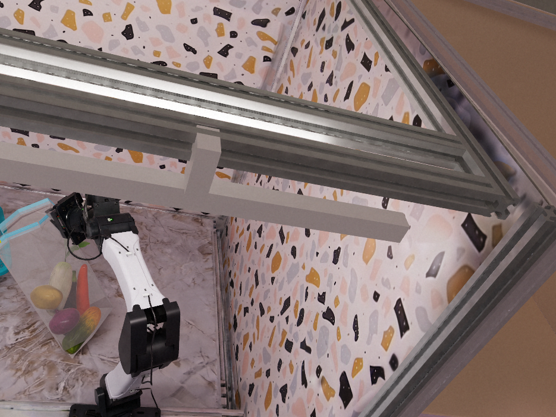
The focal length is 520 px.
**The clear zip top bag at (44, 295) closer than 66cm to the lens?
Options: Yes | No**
No

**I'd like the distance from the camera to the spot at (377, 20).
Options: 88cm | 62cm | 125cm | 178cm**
88cm

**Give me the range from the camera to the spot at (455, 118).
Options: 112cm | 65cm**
65cm

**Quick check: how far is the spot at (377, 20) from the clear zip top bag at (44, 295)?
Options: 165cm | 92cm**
92cm

